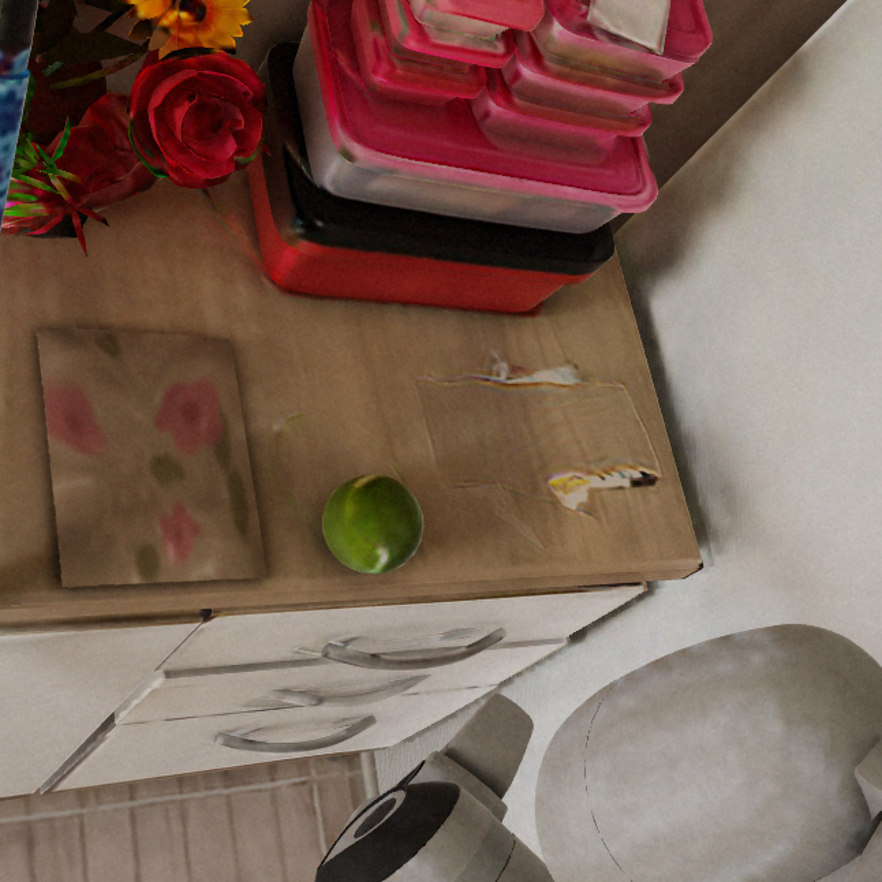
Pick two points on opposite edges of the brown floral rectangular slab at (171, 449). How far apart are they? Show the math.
Real size ≈ 12.9 cm
Edge pixels: (50, 462), (246, 442)
Size in the image = √((246 − 50)² + (462 − 442)²) = 197 px
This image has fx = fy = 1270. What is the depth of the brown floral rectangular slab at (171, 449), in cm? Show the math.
Distance = focal length × real size ÷ size in the image = 1270 × 12.9 ÷ 197 = 83.2 cm
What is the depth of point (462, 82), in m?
0.863
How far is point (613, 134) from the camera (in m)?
0.951
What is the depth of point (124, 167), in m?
0.773
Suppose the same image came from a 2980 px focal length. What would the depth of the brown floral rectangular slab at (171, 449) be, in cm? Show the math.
Distance = focal length × real size ÷ size in the image = 2980 × 12.9 ÷ 197 = 195.1 cm
